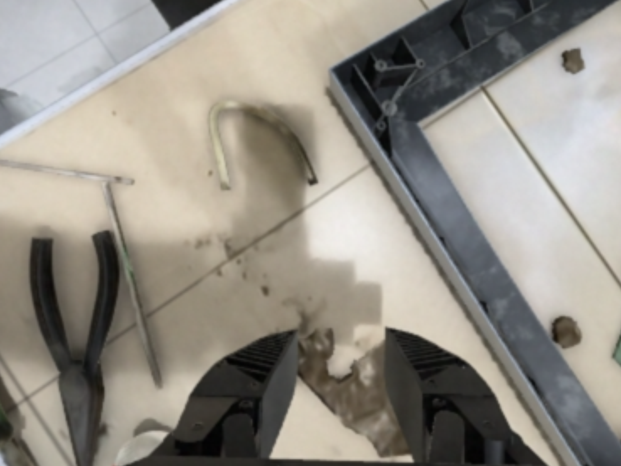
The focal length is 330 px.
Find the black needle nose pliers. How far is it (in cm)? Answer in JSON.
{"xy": [78, 407], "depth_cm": 21.6}
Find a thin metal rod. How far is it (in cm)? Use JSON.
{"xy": [140, 308], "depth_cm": 22.7}
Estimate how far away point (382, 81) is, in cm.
23.9
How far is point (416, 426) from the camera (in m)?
0.105
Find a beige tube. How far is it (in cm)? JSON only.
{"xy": [291, 135], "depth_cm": 24.0}
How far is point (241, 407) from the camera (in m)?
0.092
